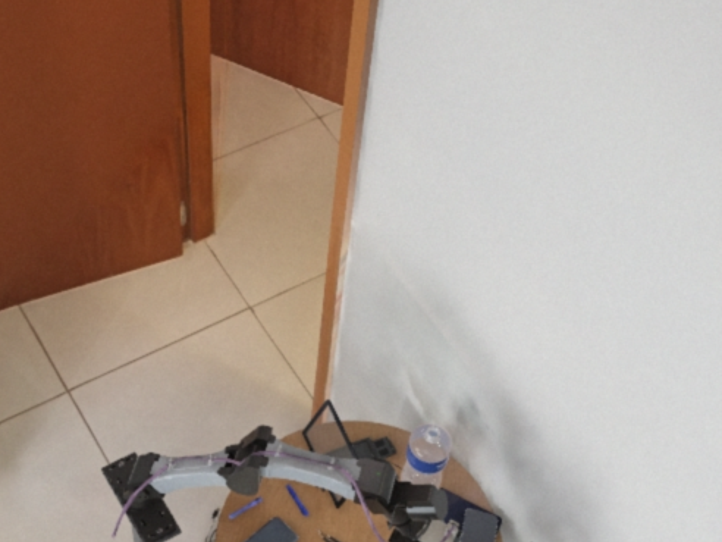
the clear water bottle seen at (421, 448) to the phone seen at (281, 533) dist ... 1.2 feet
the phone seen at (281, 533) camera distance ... 8.6 feet
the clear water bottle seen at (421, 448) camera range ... 8.3 feet
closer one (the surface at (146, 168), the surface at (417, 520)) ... the surface at (417, 520)
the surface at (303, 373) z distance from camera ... 12.3 feet
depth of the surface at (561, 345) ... 7.2 feet
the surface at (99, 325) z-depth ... 12.5 feet
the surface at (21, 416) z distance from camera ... 11.8 feet
